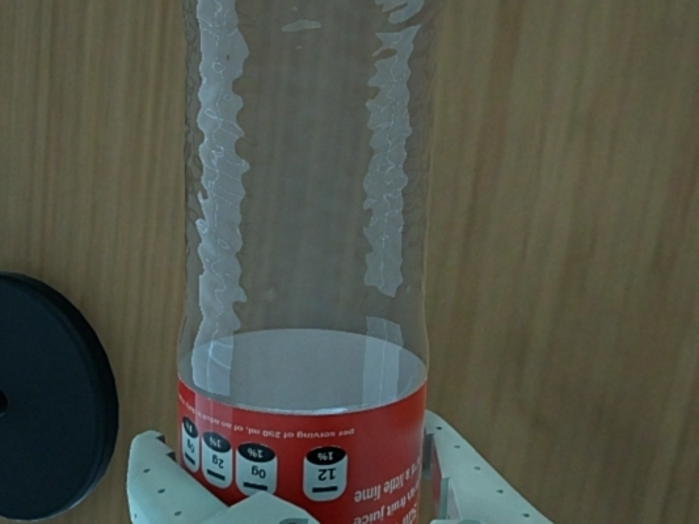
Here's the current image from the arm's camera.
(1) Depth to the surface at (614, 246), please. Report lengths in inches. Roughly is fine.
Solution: 9 inches
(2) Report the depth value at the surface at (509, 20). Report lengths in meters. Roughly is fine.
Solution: 0.23 meters
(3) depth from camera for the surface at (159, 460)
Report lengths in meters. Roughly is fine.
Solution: 0.16 meters
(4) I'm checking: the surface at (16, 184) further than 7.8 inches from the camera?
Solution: yes
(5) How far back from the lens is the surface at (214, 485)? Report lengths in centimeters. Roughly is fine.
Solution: 15 centimeters
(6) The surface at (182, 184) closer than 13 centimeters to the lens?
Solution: no
